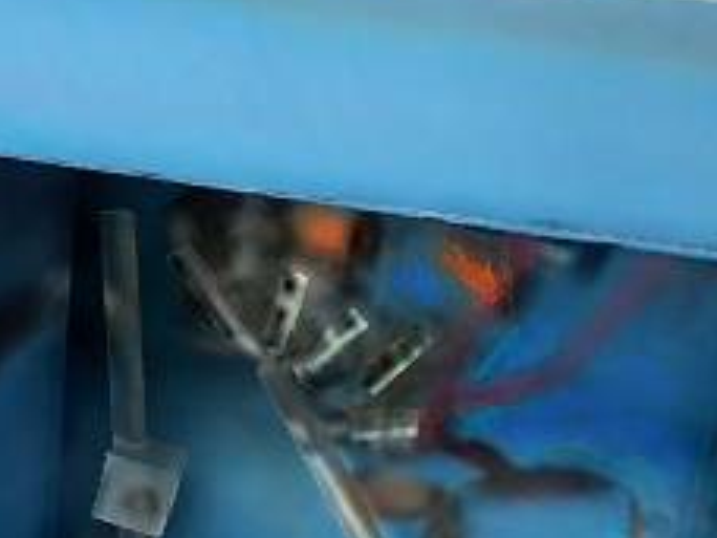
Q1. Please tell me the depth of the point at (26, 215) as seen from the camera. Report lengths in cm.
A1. 13.0 cm.

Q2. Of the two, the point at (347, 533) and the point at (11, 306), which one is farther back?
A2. The point at (347, 533).

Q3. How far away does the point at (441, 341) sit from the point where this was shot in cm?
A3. 15.1 cm.

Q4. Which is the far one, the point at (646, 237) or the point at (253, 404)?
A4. The point at (253, 404).

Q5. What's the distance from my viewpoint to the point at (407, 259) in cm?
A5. 14.9 cm.

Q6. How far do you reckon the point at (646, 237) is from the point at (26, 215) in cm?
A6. 10.5 cm.

